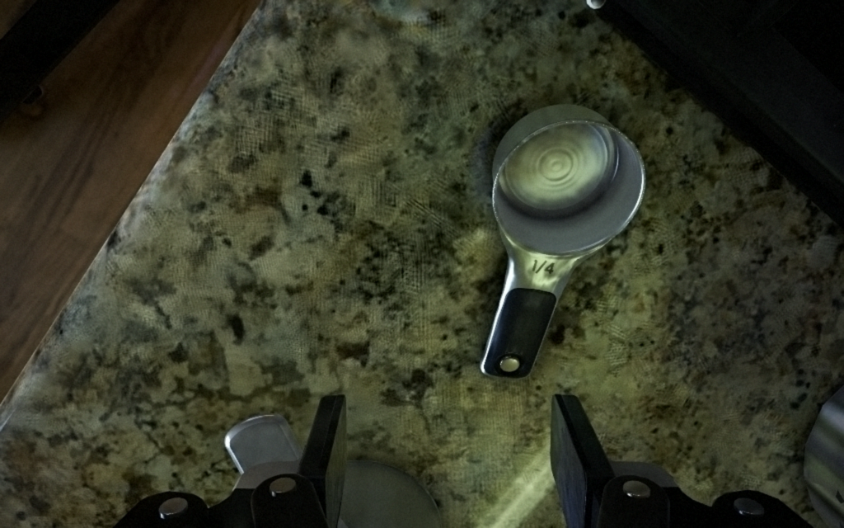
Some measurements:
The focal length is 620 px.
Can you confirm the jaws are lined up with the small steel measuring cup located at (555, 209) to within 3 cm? No
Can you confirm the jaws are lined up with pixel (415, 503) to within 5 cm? No
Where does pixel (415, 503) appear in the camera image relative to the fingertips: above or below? Below
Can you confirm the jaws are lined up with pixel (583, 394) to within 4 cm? No
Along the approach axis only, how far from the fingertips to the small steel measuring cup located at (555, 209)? Approx. 0.121 m
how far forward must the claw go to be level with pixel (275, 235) Approx. 0.115 m
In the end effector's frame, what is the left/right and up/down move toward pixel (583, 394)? Right: 0.072 m, down: 0.057 m
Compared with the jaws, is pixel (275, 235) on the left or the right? Left
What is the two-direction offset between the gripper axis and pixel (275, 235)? Left: 0.071 m, up: 0.025 m
